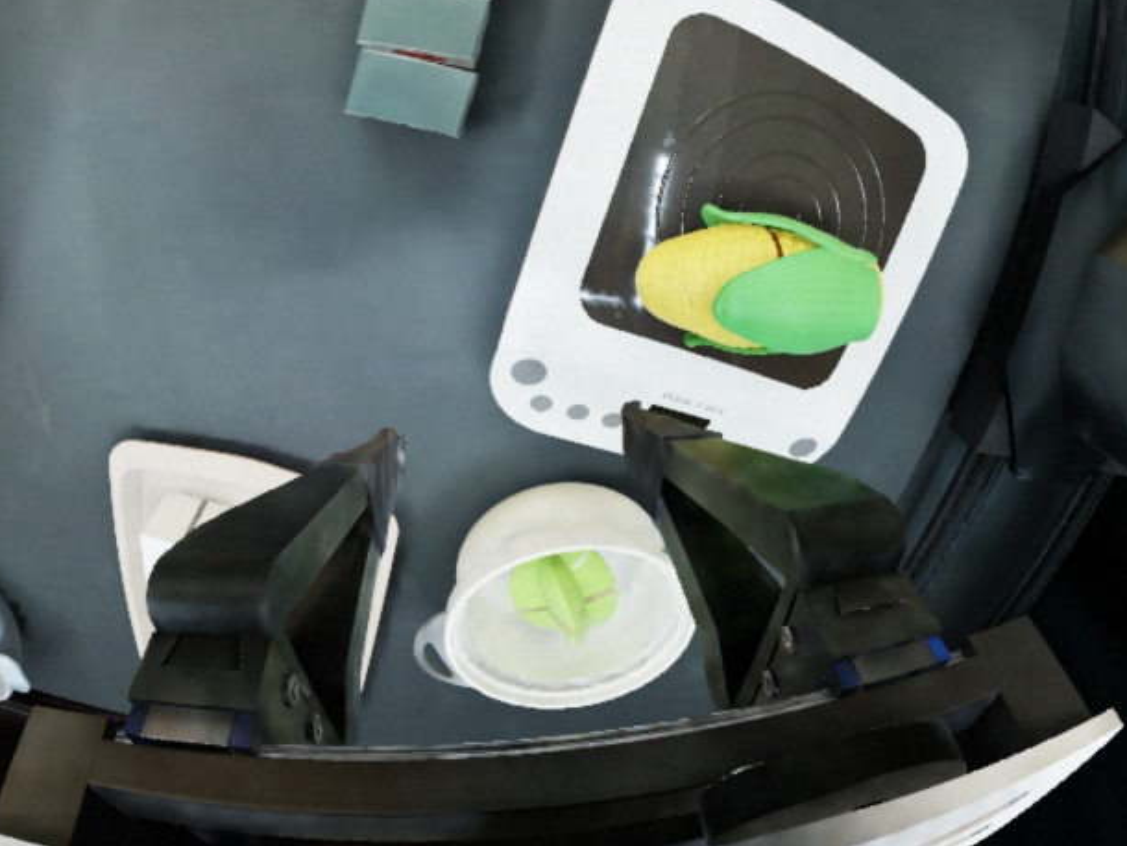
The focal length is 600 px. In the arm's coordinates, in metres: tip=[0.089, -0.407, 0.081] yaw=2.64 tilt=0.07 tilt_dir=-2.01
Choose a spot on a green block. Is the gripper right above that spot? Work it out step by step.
Green block: pixel (407, 10)
Spot straight below the gripper: (502, 339)
Gap right in the image ≈ -0.022 m
Gap up in the image ≈ 0.111 m
Image right, in the arm's axes = (cos(yaw), sin(yaw)) = (cos(2.64), sin(2.64)) = (-0.877, 0.481)
Image up, in the arm's axes = (-sin(yaw), cos(yaw)) = (-0.481, -0.877)
Move = gap right × image right + gap up × image up = -0.022 × (-0.877, 0.481) + 0.111 × (-0.481, -0.877) = (-0.034, -0.108) m
Target = tip + move = (0.089, -0.407) + (-0.034, -0.108) = (0.055, -0.515) m
Distance to move = √((-0.034)² + (-0.108)²) = 0.113 m
Lined up (within 0.02 m)? 0.113 ≥ 0.02, so no
